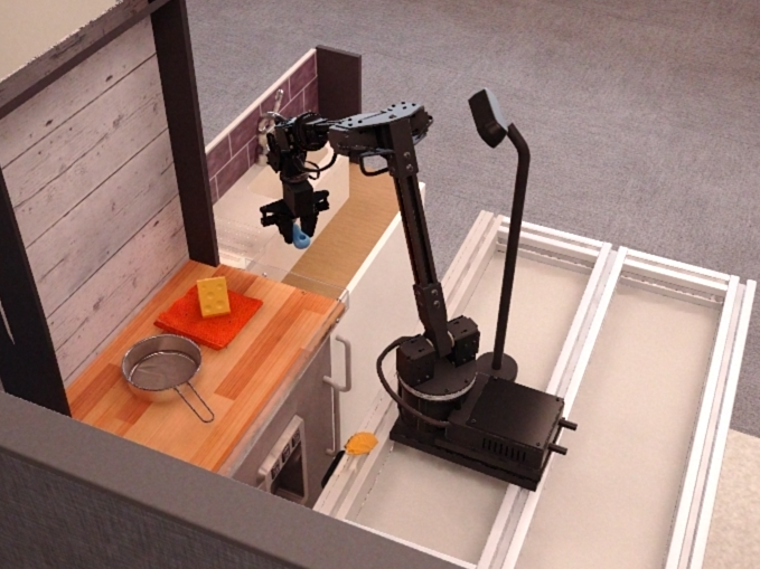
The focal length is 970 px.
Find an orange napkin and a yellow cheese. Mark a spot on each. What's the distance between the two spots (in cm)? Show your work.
Orange napkin: at (187, 313), depth ≈ 133.0 cm
Yellow cheese: at (217, 304), depth ≈ 132.2 cm
Difference in the image plane ≈ 4.5 cm
Depth difference = 133.0 - 132.2 = 0.8 cm
Distance = √(difference in the image plane² + depth difference²) = √(4.5² + 0.8²) = 4.6 cm
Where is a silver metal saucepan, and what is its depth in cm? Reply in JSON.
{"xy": [171, 358], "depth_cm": 127.6}
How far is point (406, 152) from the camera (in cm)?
101.7
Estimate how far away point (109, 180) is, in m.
1.19
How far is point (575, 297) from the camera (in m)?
1.47
